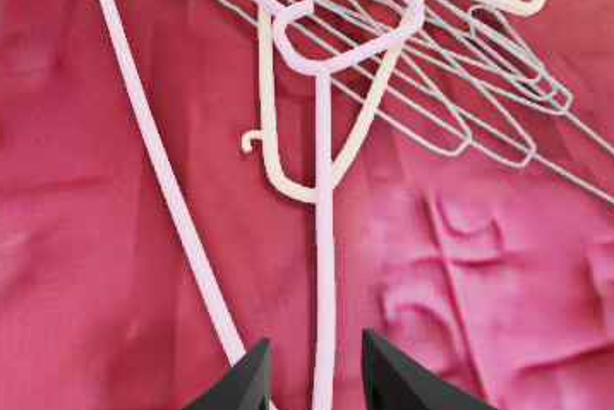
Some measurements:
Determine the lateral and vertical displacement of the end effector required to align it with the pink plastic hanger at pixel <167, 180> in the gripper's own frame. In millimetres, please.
Left 80 millimetres, then up 35 millimetres
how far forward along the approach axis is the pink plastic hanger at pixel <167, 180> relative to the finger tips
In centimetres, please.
Approx. 9.1 centimetres
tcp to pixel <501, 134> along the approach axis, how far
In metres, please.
Approx. 0.156 metres
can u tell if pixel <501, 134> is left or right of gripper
Right
